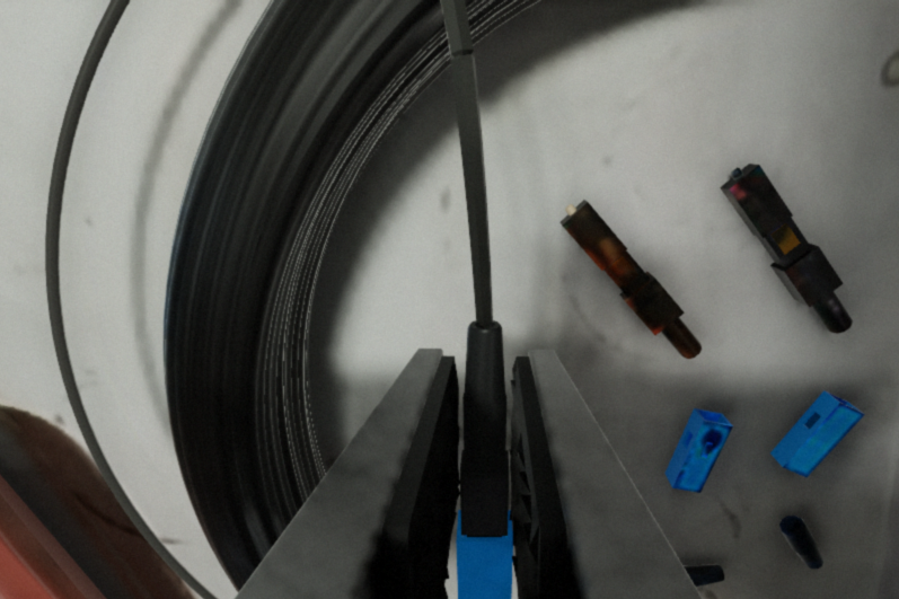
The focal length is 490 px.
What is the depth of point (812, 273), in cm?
12.8
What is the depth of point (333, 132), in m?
0.086
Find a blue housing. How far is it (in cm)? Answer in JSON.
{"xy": [701, 463], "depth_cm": 15.3}
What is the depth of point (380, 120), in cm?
10.1
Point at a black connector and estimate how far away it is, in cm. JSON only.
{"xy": [476, 461], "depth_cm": 7.5}
